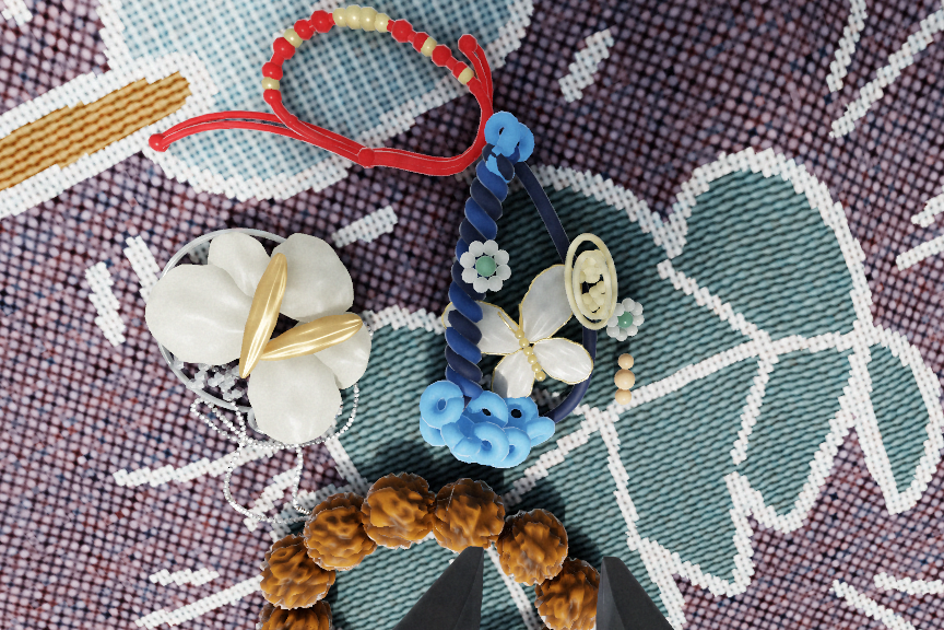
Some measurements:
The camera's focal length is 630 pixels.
**Question:** How do I reposition the tool tip sideways and up or down so it's aimed at the charm strand near column 593, row 265? In centimeters, please. Round it.
**Answer:** 1 right / 4 up

**Question:** The brown bead bracelet near column 290, row 564, left of the hand or right of it?
**Answer:** left

**Question:** Figure out whether the red cord bracelet near column 327, row 141 lies left or right of the hand.
**Answer:** left

**Question:** nearest to the jaws — the white artificial flower near column 219, row 301 or the blue twisted cord near column 479, row 442?
**Answer:** blue twisted cord

